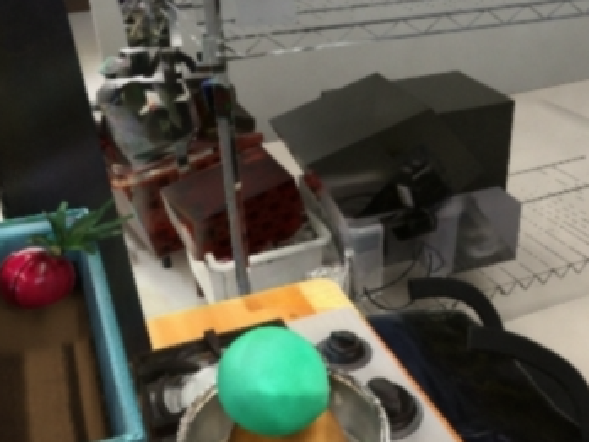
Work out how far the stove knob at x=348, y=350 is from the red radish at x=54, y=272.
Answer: approx. 246mm
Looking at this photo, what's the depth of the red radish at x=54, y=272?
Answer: approx. 496mm
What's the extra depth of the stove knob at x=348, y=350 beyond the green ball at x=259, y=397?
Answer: approx. 220mm
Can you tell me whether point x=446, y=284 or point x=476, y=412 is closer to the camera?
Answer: point x=476, y=412
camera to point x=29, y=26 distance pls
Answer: approx. 503mm
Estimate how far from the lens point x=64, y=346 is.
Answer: approx. 455mm
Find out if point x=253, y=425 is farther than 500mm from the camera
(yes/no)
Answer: no
